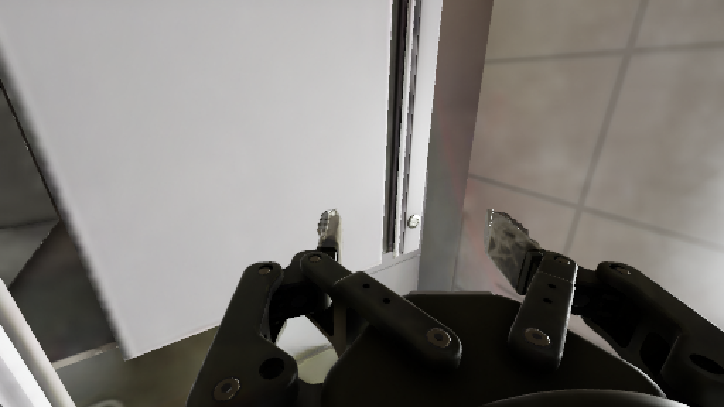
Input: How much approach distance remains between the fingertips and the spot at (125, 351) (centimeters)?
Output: 1.6 cm.
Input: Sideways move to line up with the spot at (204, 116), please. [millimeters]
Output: Left: 146 mm.
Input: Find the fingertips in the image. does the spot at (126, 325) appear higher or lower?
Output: Lower.
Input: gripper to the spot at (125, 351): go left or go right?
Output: Left.
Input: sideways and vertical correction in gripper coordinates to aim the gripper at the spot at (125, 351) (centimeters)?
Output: Left: 22.6 cm, down: 12.5 cm.
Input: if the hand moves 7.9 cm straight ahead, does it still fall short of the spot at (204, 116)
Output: No.
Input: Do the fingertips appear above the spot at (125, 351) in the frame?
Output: Yes.
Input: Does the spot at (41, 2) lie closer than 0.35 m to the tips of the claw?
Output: Yes.
